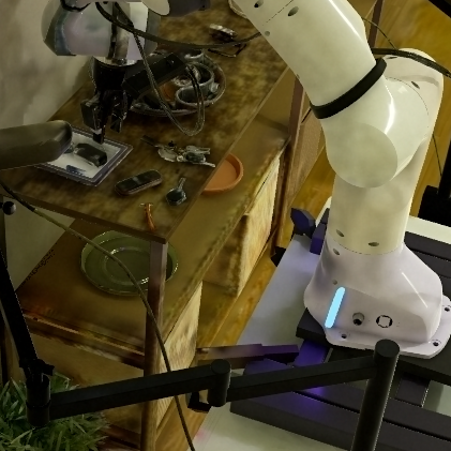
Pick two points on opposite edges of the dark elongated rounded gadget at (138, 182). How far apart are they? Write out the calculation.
Physical span ≈ 9.1 cm
Edge pixels: (116, 191), (160, 174)
Span in pixels = √((160 − 116)² + (191 − 174)²) = 47 px
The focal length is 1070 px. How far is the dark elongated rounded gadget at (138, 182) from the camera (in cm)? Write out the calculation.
Depth = focal length × physical span / span in pixels = 1070 × 9.1 / 47 = 207.2 cm
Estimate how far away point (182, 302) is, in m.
2.223
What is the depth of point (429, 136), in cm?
143.6
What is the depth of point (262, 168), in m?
2.633
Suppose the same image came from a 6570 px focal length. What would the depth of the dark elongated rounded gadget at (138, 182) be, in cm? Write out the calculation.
Depth = focal length × physical span / span in pixels = 6570 × 9.1 / 47 = 1272.1 cm
